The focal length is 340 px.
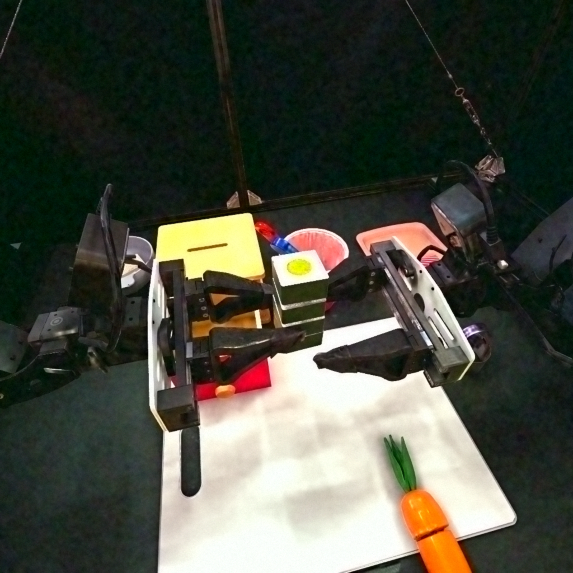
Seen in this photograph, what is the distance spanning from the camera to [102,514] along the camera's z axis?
367 millimetres

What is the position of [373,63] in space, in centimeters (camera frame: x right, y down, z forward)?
(15.6, -40.0, 60.7)

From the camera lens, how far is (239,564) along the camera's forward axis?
1.077 feet

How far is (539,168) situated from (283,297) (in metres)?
0.749

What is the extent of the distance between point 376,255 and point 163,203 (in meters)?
0.526

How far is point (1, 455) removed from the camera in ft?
1.355

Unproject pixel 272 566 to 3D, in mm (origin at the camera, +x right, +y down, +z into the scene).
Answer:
(-13, 271, 327)

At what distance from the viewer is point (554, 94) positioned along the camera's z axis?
638mm

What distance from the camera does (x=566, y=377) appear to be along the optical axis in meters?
0.454

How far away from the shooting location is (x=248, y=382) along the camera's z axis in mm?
434

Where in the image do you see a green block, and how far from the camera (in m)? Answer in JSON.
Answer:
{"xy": [309, 323], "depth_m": 0.285}

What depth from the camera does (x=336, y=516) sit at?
35.3cm

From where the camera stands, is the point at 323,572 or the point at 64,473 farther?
the point at 64,473

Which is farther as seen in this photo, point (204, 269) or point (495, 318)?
point (495, 318)

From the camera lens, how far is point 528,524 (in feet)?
1.137

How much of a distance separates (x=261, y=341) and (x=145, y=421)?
0.273 metres

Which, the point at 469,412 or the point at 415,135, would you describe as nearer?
the point at 469,412

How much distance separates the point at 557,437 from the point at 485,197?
14.13 inches
